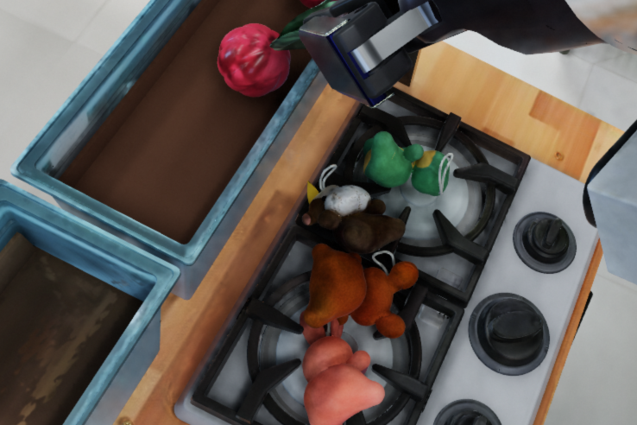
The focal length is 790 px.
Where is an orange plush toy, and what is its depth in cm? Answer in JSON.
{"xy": [367, 288], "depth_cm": 51.9}
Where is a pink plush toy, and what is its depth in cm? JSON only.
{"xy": [346, 396], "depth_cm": 47.4}
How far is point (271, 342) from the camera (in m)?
0.531
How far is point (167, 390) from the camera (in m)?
0.518
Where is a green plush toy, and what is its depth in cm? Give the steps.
Pixel: (434, 170)
Opposite edges: (363, 152), (448, 180)
Size in the image = √((448 - 363)² + (180 - 152)²) = 89 px
True size ≈ 6.8 cm
Depth = focal length × true size / size in the image = 790 × 6.8 / 89 = 60.4 cm
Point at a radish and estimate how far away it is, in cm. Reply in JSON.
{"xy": [249, 47], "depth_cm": 43.9}
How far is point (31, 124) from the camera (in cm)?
119.0
